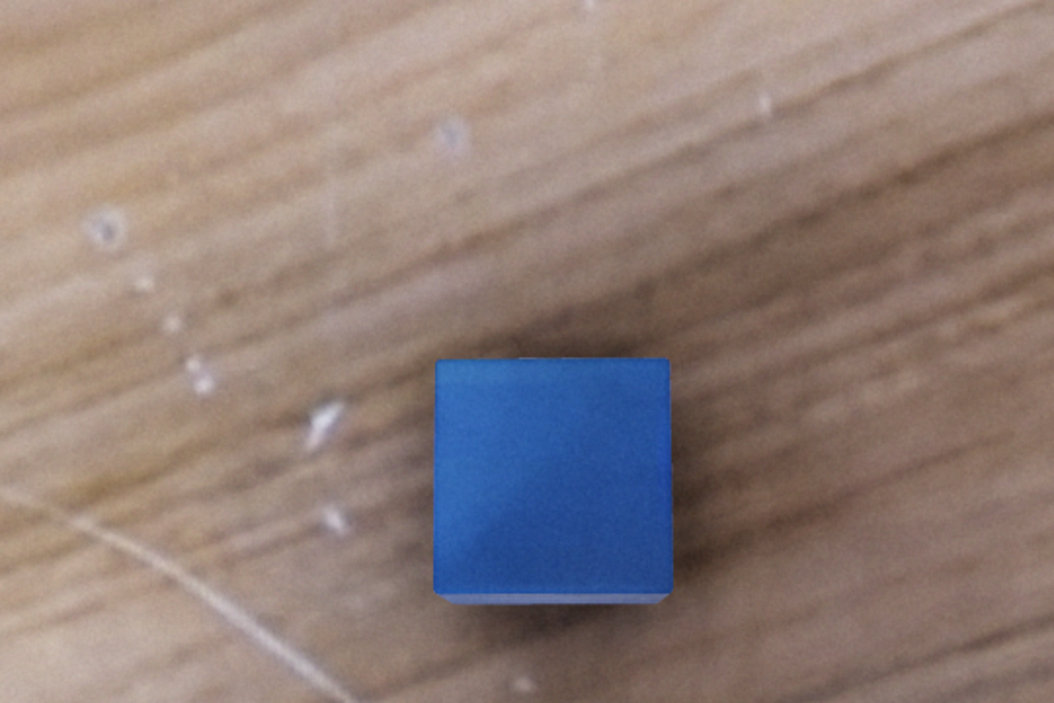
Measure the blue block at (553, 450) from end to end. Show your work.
Physical span: about 2.7 cm
Opposite edges: (553, 357), (553, 603)
Span in the image = 603 - 357 = 246 px
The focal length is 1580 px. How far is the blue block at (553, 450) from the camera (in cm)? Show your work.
Distance from the camera = focal length * physical span / span in the image = 1580 * 2.7 / 246 = 17.3 cm
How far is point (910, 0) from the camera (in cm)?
20.4
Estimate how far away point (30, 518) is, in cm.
19.7
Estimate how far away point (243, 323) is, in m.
0.200
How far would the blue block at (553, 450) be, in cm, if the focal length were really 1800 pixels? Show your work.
Distance from the camera = focal length * physical span / span in the image = 1800 * 2.7 / 246 = 19.8 cm
